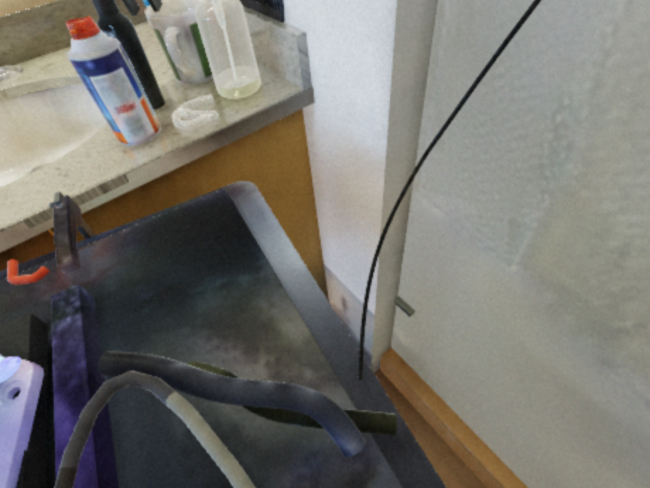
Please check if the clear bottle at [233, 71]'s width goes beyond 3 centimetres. yes
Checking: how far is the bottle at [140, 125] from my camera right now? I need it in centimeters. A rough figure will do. 51
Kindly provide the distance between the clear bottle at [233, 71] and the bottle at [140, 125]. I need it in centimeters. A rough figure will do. 16
